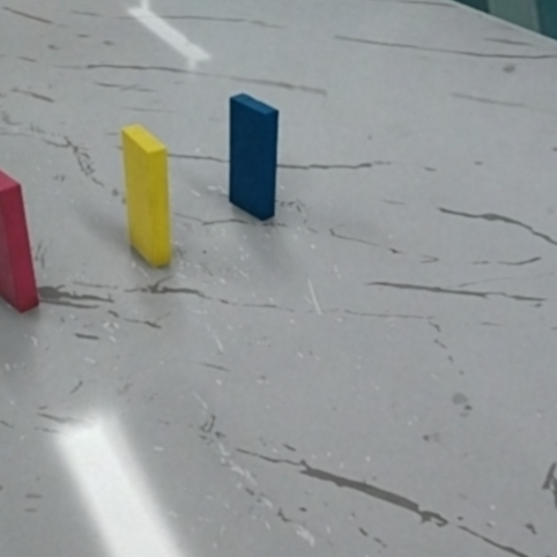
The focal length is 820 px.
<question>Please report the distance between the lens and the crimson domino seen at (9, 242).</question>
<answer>24.2 centimetres</answer>
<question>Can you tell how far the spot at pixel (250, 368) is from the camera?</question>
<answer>24.2 centimetres</answer>
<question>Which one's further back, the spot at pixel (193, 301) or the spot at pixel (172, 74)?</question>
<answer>the spot at pixel (172, 74)</answer>
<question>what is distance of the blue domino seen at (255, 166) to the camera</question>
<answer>29.7 centimetres</answer>
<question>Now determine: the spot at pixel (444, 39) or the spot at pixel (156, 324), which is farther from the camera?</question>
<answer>the spot at pixel (444, 39)</answer>
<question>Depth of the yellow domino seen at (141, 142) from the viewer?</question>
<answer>26.0 centimetres</answer>
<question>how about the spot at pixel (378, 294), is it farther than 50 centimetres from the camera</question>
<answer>no</answer>
